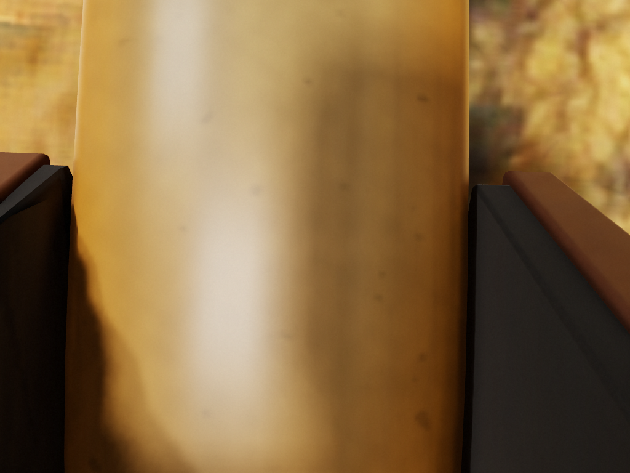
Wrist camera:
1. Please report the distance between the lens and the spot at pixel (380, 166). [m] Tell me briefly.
The depth at the spot at pixel (380, 166) is 0.047 m.
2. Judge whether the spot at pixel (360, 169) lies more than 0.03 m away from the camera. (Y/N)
Y.
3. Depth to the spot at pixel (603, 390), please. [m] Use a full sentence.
Seen from the camera, the spot at pixel (603, 390) lies at a depth of 0.031 m.
